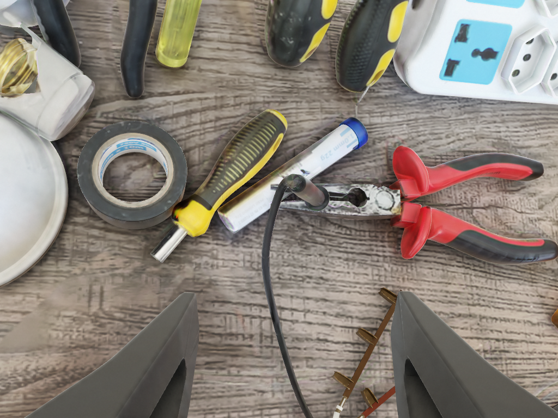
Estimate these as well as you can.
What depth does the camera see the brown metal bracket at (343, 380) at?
Looks like 24.6 centimeters.

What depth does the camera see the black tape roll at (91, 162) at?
Looks like 22.9 centimeters.

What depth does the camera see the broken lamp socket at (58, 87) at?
Looks like 21.7 centimeters.

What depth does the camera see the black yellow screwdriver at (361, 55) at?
Looks like 25.7 centimeters.

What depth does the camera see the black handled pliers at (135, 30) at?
Looks like 22.5 centimeters.

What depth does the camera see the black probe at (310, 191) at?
Looks like 17.8 centimeters.

